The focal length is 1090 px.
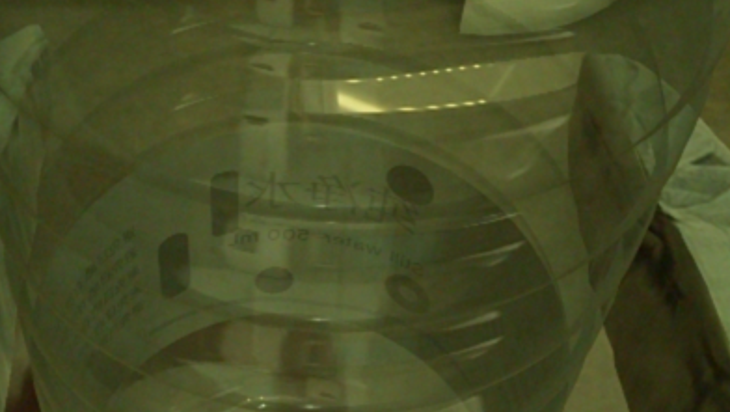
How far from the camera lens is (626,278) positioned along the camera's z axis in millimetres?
106

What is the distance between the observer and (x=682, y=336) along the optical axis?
0.09 m

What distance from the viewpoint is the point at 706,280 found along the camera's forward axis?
9.1cm

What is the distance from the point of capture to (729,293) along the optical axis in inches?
3.54
